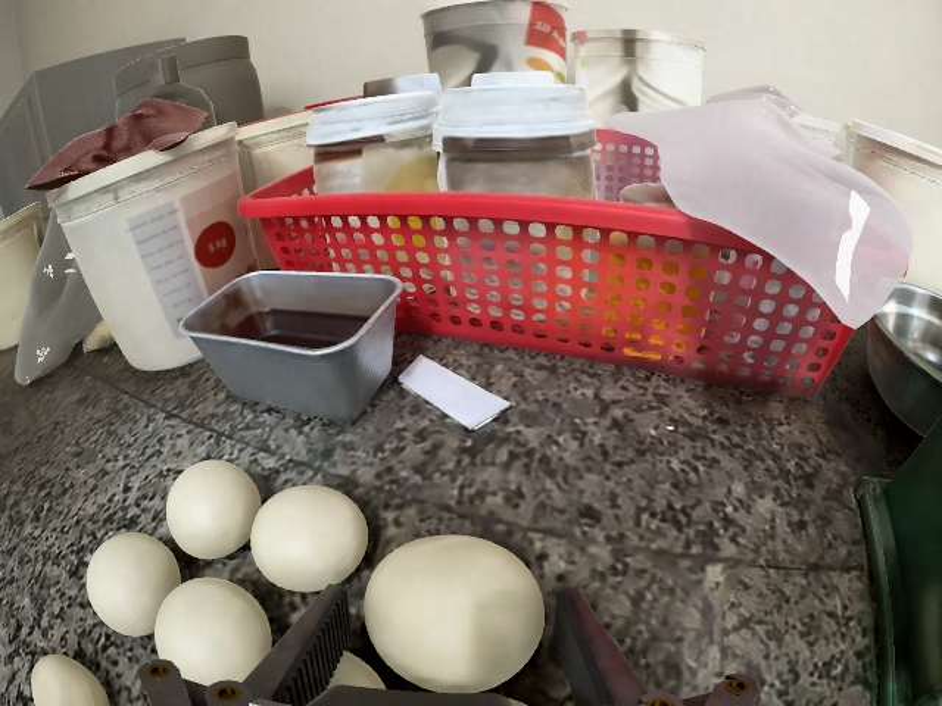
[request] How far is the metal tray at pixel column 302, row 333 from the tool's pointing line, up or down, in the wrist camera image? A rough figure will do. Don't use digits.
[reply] Twelve centimetres up.
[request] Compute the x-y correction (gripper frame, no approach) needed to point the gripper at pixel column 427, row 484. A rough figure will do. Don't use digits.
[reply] Two centimetres to the left, three centimetres up.
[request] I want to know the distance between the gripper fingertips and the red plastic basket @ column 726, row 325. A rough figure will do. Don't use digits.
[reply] Twenty-one centimetres.
